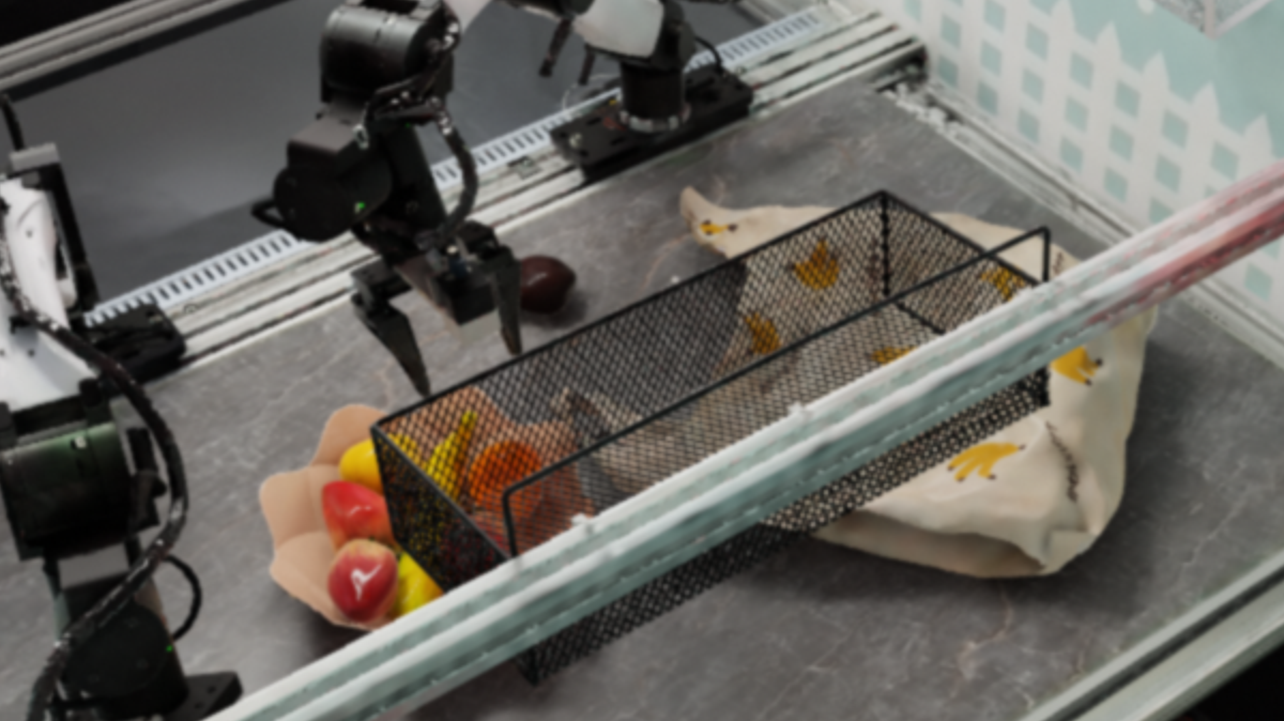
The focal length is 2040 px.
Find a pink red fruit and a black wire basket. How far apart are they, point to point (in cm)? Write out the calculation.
Pink red fruit: at (375, 587), depth ≈ 145.4 cm
Black wire basket: at (424, 559), depth ≈ 111.0 cm
Difference across the image ≈ 10.3 cm
Depth difference = 145.4 - 111.0 = 34.4 cm
Straight-line distance = sqrt(difference across the image^2 + depth difference^2) = sqrt(10.3^2 + 34.4^2) = 35.9 cm
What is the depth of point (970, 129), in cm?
204.8
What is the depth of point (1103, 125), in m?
1.92
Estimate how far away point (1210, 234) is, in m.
1.18
